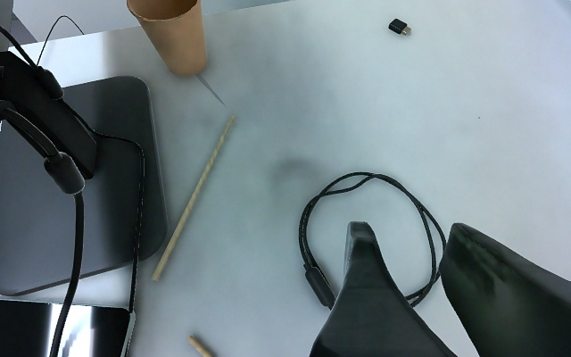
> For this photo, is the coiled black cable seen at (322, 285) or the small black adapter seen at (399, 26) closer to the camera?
coiled black cable
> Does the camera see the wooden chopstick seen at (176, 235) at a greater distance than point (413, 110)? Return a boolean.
false
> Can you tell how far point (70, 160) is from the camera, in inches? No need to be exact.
8
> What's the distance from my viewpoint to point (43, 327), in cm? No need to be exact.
26
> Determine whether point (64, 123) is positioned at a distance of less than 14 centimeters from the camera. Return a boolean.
false
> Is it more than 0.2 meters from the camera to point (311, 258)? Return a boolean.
true
